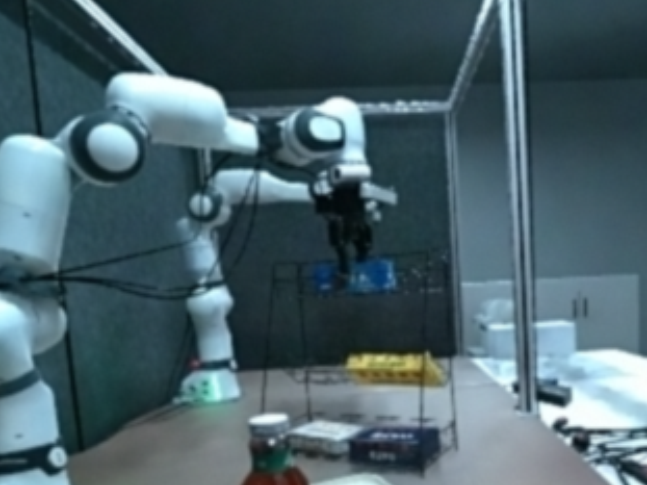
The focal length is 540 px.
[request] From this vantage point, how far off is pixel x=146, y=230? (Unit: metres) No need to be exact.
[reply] 2.2
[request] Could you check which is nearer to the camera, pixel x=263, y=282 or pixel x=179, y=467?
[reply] pixel x=179, y=467
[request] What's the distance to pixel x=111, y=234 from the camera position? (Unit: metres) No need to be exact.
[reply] 1.9
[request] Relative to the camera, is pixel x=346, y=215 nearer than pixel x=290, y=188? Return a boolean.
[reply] true
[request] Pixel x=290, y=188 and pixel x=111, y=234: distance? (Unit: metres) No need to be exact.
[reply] 0.6
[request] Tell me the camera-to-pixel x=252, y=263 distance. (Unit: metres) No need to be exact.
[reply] 2.7
